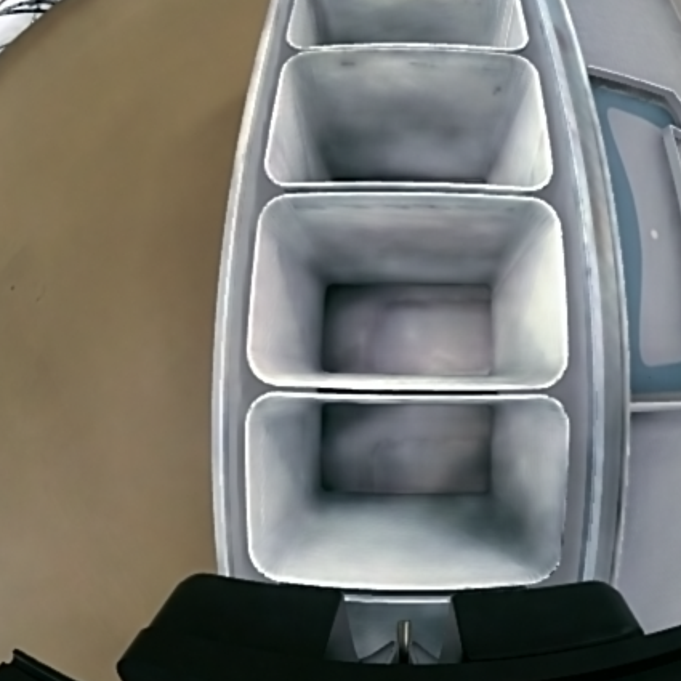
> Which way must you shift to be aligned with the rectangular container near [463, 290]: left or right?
right
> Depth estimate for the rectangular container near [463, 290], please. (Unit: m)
around 0.212 m
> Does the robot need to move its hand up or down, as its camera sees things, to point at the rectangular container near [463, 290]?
up
